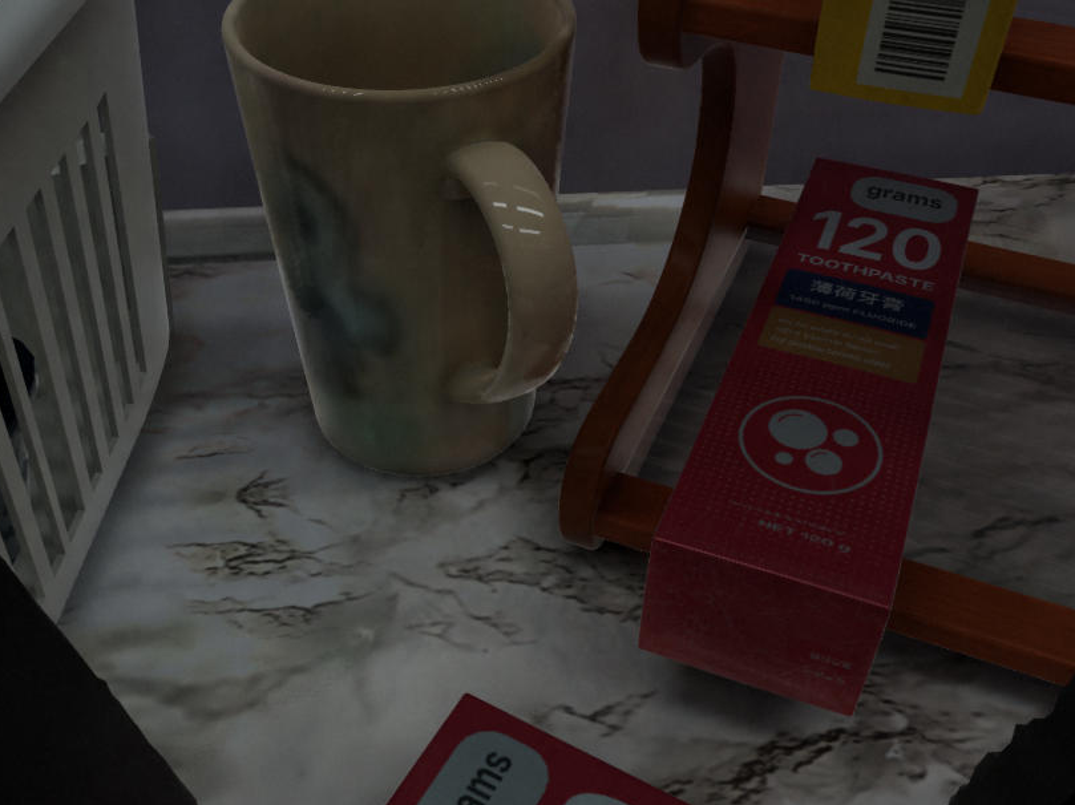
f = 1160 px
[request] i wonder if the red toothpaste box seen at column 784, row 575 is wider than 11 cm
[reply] no
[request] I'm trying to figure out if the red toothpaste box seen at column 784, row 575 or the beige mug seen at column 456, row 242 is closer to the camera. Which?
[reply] the red toothpaste box
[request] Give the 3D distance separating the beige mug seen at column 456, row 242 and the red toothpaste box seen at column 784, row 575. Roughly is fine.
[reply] roughly 12 cm
